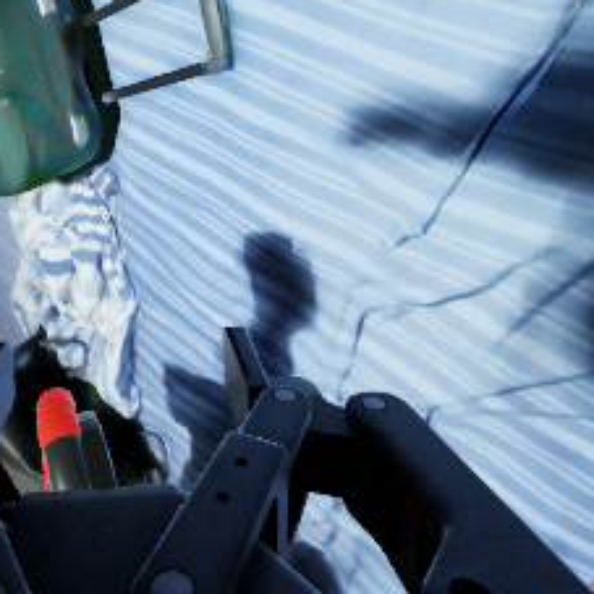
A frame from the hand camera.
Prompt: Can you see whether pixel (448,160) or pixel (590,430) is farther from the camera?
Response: Pixel (590,430).

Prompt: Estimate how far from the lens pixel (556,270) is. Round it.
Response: 46 cm.

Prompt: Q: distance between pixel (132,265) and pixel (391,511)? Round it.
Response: 66 cm.

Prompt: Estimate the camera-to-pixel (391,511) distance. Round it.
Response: 13 cm.

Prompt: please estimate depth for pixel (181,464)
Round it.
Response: 87 cm.

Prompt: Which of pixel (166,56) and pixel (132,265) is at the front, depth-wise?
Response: Pixel (166,56).

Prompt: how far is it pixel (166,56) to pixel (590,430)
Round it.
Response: 54 cm.

